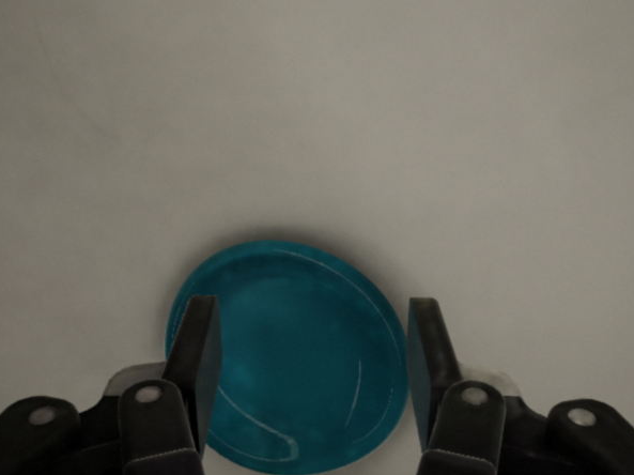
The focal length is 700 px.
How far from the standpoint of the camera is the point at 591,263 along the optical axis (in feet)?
0.821

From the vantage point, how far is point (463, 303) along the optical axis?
26.3cm

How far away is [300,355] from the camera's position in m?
0.278

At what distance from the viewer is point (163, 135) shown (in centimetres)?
25.6

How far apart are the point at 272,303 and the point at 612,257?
12.5 centimetres

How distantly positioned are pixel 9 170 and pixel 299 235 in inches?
4.53

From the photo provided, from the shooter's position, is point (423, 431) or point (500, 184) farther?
point (500, 184)

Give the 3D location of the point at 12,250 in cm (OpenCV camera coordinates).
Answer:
(-12.3, 0.5, 28.4)

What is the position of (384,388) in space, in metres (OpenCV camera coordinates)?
(0.026, 0.057, 0.268)

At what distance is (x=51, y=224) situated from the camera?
0.276 m

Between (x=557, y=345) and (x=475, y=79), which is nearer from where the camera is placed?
(x=475, y=79)

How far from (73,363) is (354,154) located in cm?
15.1

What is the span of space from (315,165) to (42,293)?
128 mm

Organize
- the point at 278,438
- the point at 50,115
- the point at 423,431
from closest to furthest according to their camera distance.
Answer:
the point at 423,431, the point at 50,115, the point at 278,438

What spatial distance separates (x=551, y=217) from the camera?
0.246m

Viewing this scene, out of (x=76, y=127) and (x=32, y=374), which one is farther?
(x=32, y=374)

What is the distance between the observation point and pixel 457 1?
225mm

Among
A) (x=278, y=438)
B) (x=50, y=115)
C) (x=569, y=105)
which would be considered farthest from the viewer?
(x=278, y=438)

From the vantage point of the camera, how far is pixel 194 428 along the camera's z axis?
5.74 inches

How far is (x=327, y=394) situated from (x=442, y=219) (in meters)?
0.086

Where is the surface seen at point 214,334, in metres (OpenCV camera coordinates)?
(-0.024, 0.023, 0.168)

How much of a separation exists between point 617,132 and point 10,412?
199 mm

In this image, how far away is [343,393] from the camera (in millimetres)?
281
